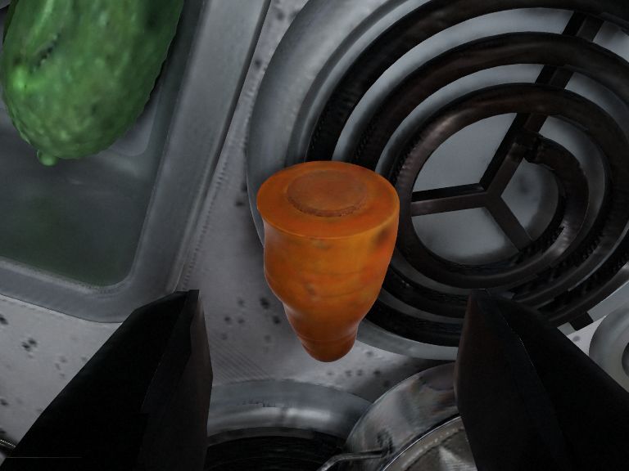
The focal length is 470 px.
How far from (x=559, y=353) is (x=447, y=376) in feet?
0.308

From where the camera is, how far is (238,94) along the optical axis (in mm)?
127

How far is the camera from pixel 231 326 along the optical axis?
0.563 ft

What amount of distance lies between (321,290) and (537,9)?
86 mm

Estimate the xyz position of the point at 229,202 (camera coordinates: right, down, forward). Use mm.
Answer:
(-27, -10, 146)

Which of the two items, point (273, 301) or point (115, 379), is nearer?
point (115, 379)

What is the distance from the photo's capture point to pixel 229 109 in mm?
128

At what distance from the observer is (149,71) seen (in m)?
0.156

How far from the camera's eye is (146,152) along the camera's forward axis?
8.11 inches

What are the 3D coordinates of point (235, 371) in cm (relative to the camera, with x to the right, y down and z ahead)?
(-3.1, 5.4, 18.3)

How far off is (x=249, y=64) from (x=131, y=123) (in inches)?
2.64

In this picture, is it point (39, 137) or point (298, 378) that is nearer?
point (39, 137)

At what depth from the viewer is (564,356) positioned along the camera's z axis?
2.88 inches

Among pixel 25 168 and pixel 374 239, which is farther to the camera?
pixel 25 168

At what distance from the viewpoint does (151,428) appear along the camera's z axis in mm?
61

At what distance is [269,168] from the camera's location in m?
0.127

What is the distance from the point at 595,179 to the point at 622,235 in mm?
24
